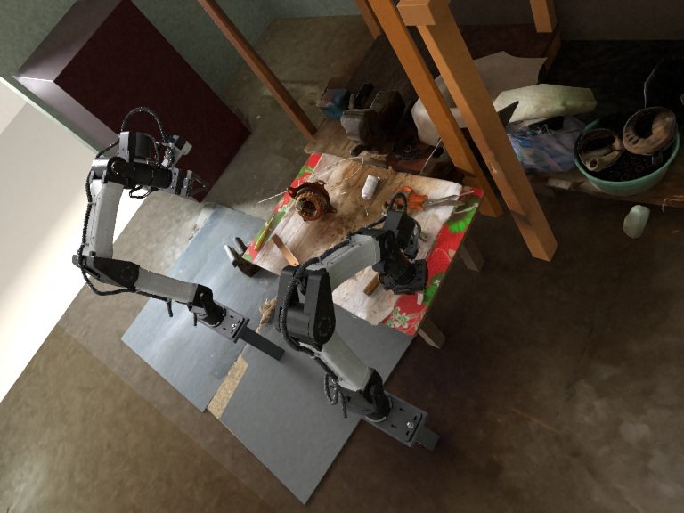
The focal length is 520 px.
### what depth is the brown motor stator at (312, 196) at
1.48m

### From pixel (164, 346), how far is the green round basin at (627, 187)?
1.73m

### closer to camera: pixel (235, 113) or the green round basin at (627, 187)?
the green round basin at (627, 187)

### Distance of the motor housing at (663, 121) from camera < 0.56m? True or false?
false

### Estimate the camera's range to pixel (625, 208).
1.48m

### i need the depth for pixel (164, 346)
2.10m

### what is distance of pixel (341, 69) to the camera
2.47m

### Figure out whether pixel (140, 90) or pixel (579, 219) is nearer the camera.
pixel (579, 219)

